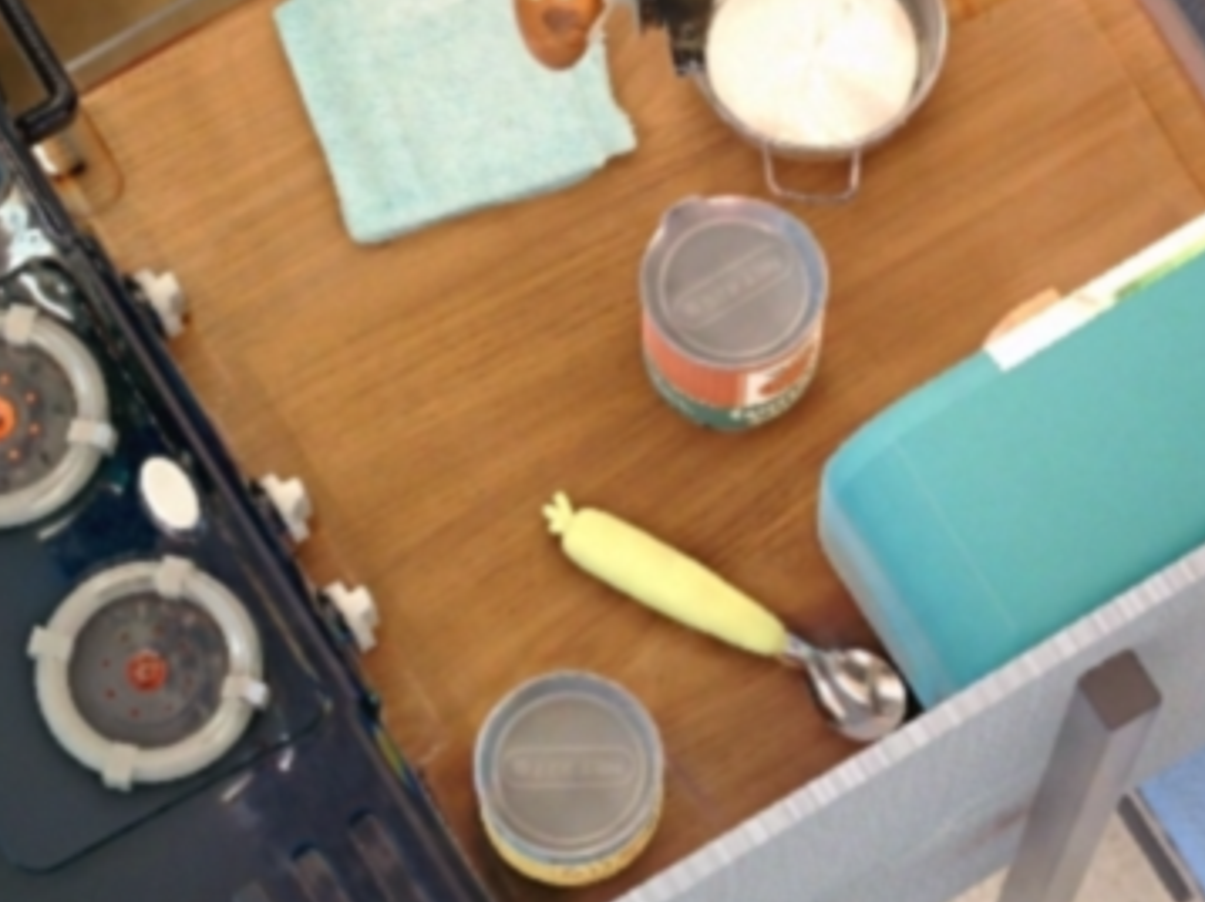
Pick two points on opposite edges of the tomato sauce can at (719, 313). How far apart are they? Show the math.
Physical size ≈ 6.5 cm
Opposite edges: (643, 313), (824, 313)
Size in pixels = 824 - 643 = 181 px
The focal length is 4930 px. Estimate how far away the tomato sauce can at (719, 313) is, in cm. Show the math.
Distance = focal length × physical size / size in pixels = 4930 × 6.5 / 181 = 177.0 cm
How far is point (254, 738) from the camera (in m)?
1.748
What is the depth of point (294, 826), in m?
1.743
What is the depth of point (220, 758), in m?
1.745
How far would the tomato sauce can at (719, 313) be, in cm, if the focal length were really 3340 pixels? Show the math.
Distance = focal length × physical size / size in pixels = 3340 × 6.5 / 181 = 119.9 cm
